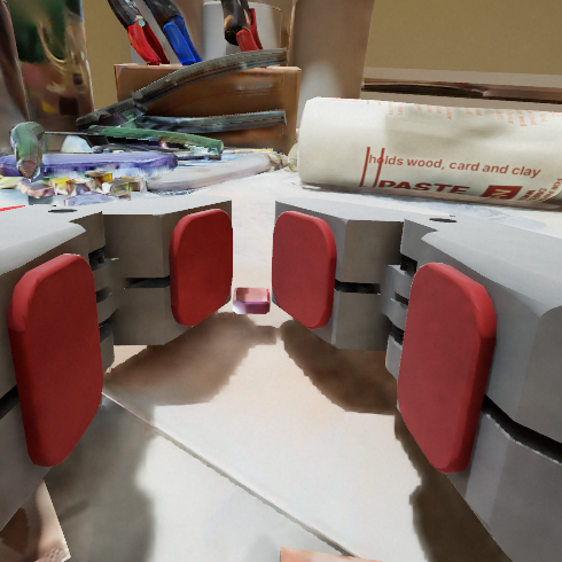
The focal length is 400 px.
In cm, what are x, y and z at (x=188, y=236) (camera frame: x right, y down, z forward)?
(-2.4, -1.1, 10.1)

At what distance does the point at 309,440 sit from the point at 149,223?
0.07 meters

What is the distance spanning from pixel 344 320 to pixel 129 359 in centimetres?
6.9

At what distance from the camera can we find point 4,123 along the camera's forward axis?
0.34m

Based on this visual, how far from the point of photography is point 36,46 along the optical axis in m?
0.41

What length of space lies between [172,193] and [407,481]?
238mm

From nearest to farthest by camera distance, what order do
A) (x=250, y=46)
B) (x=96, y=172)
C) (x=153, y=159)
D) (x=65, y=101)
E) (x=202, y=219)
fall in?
(x=202, y=219) < (x=96, y=172) < (x=153, y=159) < (x=250, y=46) < (x=65, y=101)

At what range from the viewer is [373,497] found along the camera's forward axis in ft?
0.30

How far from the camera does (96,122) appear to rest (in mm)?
407

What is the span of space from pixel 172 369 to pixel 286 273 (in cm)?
4.6

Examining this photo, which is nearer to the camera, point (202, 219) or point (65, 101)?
point (202, 219)

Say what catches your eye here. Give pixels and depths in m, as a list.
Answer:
- small pink tile (244, 301): 0.132 m
- white glue bottle (497, 143): 0.278 m
- red handled pliers (240, 21): 0.379 m

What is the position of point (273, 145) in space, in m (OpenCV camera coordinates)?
(-0.009, -0.144, 0.423)

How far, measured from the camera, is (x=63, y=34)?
1.375 ft

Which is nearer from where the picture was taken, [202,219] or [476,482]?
[476,482]

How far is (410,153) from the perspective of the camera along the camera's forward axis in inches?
11.19

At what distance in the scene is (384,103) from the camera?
29.2 cm

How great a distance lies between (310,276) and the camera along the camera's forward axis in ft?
0.36
